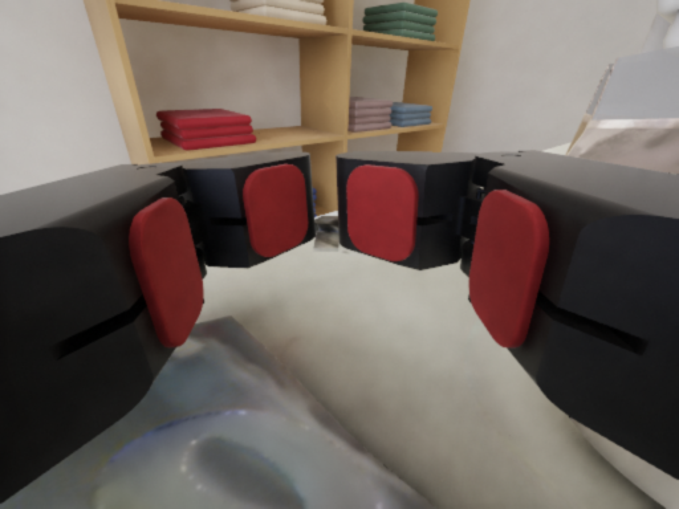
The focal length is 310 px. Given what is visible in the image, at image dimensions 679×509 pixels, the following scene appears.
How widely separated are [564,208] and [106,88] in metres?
1.670

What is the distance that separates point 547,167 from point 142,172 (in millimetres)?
112

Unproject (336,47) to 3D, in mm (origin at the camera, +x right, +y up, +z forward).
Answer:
(-16, 975, 1476)

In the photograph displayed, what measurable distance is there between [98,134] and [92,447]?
1614 mm

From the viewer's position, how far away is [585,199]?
2.11 inches

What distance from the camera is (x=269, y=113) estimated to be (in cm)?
172.6

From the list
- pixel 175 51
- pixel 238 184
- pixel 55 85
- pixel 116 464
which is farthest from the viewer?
pixel 175 51

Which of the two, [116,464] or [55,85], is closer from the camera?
[116,464]

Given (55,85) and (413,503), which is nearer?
(413,503)

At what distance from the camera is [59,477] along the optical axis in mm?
78

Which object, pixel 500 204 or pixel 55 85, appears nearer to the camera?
pixel 500 204

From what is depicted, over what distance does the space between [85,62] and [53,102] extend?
0.190m

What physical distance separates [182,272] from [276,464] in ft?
0.186

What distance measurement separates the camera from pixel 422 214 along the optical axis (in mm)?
106

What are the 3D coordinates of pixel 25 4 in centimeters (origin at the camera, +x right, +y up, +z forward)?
(-103.6, 82.6, 103.8)

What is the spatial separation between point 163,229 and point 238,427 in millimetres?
60

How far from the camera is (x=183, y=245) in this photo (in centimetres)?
8.3

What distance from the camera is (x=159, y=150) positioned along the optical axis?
3.921ft

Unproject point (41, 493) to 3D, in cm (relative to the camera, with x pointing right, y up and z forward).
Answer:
(-7.1, -5.7, 7.5)

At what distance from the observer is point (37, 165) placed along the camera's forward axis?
1.210 m

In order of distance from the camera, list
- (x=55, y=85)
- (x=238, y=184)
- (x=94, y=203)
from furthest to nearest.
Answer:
(x=55, y=85) > (x=238, y=184) > (x=94, y=203)

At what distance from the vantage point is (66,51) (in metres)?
1.140

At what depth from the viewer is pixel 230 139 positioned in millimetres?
1283
